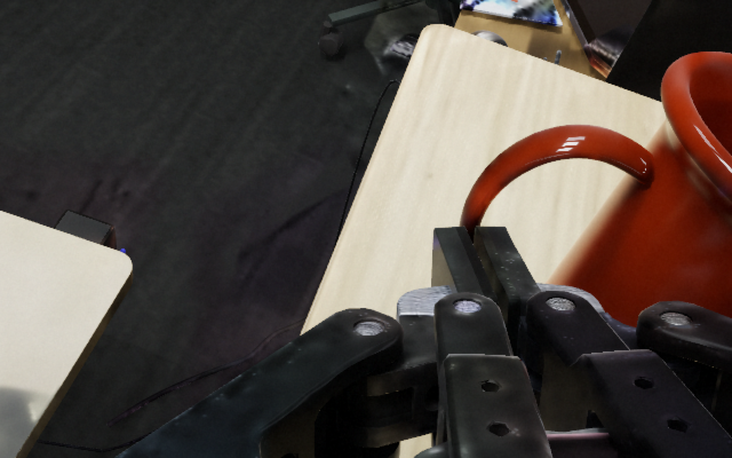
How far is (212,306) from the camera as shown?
1.417 metres

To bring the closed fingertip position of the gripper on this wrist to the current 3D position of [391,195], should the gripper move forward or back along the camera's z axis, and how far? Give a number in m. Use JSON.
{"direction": "forward", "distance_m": 0.138}

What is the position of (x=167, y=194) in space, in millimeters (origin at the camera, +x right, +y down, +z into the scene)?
(-437, -77, 1558)

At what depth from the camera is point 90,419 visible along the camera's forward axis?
1.234m

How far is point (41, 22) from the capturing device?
1794 mm

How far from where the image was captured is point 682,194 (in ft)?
0.468

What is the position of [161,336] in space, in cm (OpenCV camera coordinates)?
(-39.1, 20.5, 135.5)

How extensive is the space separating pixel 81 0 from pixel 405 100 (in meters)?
1.794

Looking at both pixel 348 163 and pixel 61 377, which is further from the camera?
pixel 348 163

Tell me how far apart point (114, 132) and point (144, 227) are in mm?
282

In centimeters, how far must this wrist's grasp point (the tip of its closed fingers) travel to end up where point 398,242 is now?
12.4

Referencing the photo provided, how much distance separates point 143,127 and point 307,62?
19.52 inches

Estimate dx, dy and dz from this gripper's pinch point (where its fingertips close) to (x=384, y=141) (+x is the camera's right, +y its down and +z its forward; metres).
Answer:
(-0.016, -0.049, 0.157)

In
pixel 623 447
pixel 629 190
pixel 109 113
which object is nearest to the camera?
pixel 623 447

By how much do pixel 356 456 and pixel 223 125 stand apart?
165.6cm

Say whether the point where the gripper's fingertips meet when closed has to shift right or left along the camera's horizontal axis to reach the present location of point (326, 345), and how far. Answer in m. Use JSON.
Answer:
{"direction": "left", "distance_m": 0.031}

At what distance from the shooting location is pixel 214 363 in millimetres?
1345

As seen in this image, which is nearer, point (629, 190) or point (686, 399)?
point (686, 399)

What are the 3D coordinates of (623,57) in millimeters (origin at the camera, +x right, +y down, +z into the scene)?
(209, -139, 573)

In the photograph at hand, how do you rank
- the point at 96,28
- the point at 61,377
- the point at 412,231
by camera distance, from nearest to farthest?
the point at 412,231 < the point at 61,377 < the point at 96,28

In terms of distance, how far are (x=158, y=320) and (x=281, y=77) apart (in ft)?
2.551

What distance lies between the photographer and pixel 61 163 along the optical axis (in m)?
1.547

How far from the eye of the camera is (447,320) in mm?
120

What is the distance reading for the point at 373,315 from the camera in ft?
0.403

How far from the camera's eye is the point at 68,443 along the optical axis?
120.2cm

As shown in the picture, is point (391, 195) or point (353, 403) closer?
point (353, 403)

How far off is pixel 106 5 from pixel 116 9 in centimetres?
2.9
